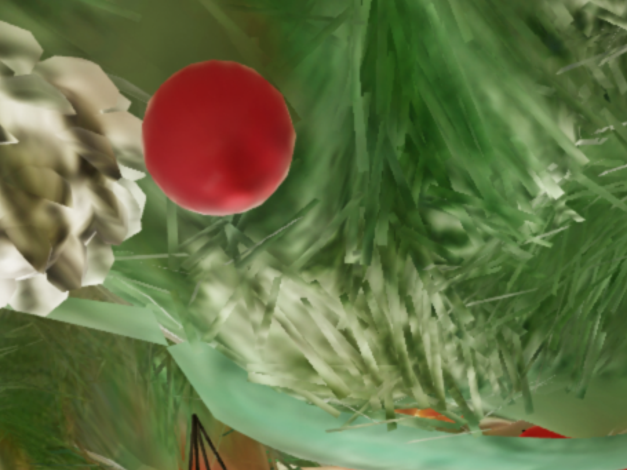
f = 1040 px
Could you estimate how much farther the surface at (18, 357) is from the camera than the berry at (239, 138)? I need it in inches. Round it.
6
i need the depth for the surface at (473, 323)
I need it in inches. Round it.
6
How far apart are the surface at (26, 371) and the berry at (239, 138) in real space, point to point? I need it in inches. Round it.
7
Give the depth of the surface at (101, 251) relative to the camera. I need it in inches. Round it.
5
What's the camera depth reading for the surface at (26, 371)? I need it in inches. Round it.
11
